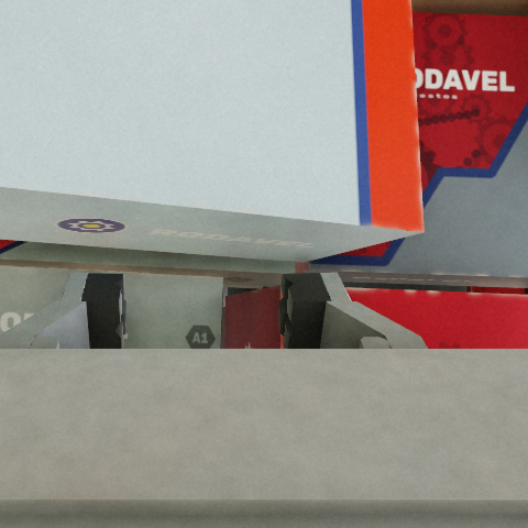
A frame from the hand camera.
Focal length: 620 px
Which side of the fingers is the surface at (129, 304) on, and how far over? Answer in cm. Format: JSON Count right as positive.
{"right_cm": -2.4}
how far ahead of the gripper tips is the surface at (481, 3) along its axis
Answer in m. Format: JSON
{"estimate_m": 0.096}
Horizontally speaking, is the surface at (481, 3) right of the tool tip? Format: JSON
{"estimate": true}
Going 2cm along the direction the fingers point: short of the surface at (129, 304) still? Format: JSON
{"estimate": true}
